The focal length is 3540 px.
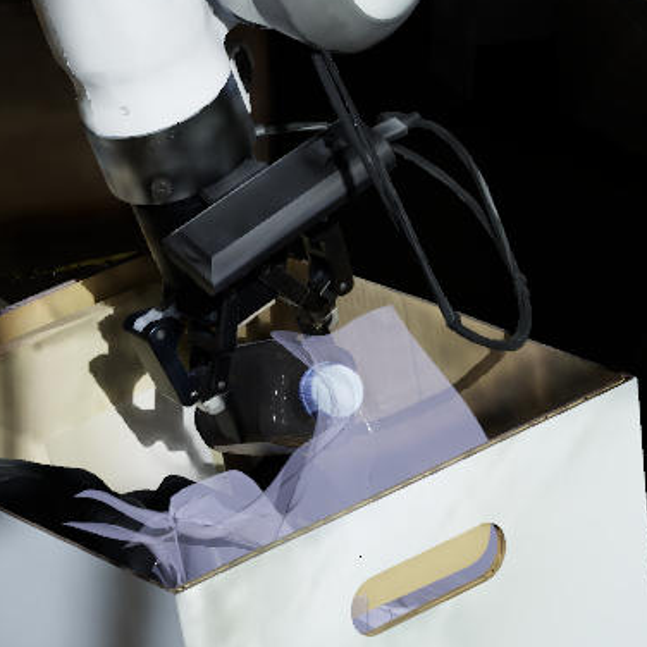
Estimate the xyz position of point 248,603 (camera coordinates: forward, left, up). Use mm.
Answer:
(1768, 37, -140)

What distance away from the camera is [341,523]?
5.888ft

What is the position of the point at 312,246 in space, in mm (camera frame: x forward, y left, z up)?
(2054, 6, 44)

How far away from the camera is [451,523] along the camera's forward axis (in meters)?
1.843

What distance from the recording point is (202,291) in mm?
1995

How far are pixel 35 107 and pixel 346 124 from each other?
0.830 meters

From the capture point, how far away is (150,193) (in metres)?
1.937

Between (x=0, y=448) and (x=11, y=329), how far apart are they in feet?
0.267

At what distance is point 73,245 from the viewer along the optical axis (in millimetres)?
2739

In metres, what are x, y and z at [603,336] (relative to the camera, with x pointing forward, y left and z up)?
(3.759, -0.297, -0.014)

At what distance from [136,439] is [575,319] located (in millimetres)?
1712

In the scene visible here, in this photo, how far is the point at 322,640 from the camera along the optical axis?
1.804 metres

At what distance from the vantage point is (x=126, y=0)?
1870 mm

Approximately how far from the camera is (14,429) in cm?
208.0

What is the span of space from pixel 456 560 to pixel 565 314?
1955 mm

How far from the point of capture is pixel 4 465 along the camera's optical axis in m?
1.956

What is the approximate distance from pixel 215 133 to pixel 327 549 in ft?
0.864
